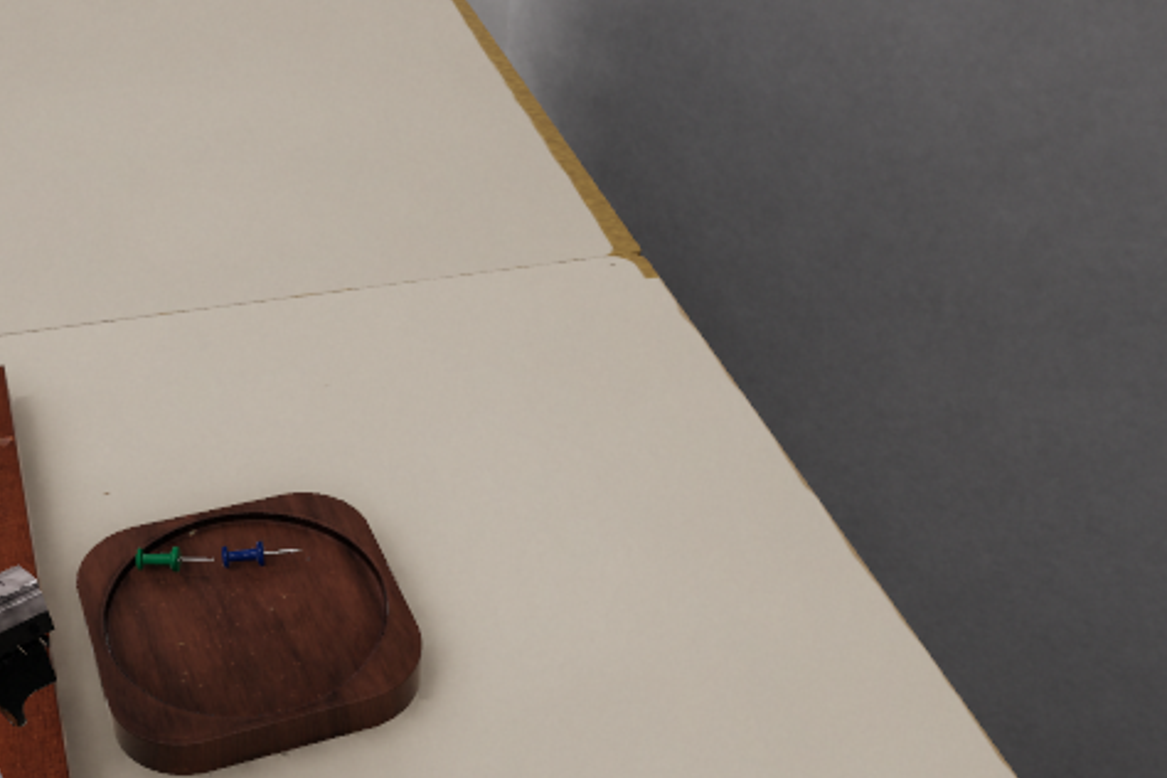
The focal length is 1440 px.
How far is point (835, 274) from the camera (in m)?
0.94
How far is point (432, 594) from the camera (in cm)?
45.3
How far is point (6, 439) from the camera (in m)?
0.47
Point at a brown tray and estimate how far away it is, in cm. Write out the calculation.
Position in the image: (291, 658)
Edges: (96, 669), (400, 588)
Apparent size = sqrt((400 - 96)**2 + (669 - 588)**2) = 315 px
Physical size ~ 9.1 cm
Distance = focal length * physical size / apparent size = 1440 * 9.1 / 315 = 41.6 cm
